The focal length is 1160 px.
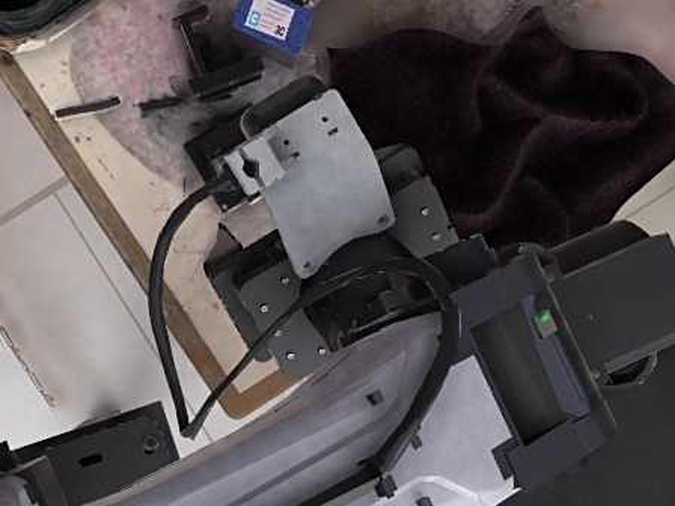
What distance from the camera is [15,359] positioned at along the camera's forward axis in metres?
1.340

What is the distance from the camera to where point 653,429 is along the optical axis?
950mm

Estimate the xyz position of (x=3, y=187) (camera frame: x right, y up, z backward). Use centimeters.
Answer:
(-38.3, 7.6, -129.4)

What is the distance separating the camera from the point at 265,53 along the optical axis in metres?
0.702

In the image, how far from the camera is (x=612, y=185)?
713 millimetres

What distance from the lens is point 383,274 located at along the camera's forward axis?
1.660 feet

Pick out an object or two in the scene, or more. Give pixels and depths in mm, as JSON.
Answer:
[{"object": "ink cartridge", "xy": [262, 23], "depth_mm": 673}, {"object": "black plastic clip", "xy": [246, 76], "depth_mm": 694}]

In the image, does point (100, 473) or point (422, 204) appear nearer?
point (422, 204)

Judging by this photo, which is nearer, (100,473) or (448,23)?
(100,473)

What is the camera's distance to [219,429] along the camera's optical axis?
1.362 meters

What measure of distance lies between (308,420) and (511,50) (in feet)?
1.444

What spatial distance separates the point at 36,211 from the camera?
53.36 inches

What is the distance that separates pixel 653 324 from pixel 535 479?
0.117m

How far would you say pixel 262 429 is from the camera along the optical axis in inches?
12.82

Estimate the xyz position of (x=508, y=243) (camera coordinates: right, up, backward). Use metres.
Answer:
(0.100, 0.006, -0.707)

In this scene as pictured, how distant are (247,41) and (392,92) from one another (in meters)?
0.094

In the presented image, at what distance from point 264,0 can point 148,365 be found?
0.761 m
